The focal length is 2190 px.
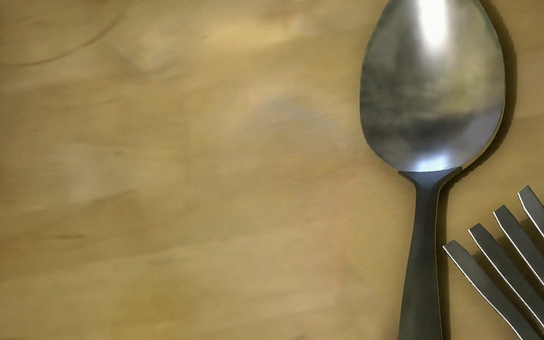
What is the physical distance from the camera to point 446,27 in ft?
2.056

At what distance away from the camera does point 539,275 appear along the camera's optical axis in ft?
1.853

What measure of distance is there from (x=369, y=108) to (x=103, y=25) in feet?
0.338

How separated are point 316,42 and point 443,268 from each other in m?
0.097

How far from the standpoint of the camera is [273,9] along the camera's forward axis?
26.19 inches

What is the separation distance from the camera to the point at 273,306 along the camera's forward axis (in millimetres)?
594

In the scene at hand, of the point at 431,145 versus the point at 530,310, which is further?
the point at 431,145

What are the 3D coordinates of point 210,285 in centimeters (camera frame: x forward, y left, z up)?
(60.3, 1.7, -3.2)

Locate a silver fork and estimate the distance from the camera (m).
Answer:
(522, 326), 0.560 m

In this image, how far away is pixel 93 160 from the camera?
2.109ft

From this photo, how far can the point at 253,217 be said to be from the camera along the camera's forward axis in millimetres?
615

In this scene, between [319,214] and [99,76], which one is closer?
[319,214]

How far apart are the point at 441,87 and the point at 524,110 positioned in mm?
25

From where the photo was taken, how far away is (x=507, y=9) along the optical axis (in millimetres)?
643

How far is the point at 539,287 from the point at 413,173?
5.0 centimetres

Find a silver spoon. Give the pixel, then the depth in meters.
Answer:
(433, 76), 0.625 meters

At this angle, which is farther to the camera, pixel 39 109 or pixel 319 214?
pixel 39 109

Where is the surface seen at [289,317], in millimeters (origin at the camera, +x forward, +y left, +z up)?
(590, -5, -40)

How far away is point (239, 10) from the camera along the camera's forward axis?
0.668 metres
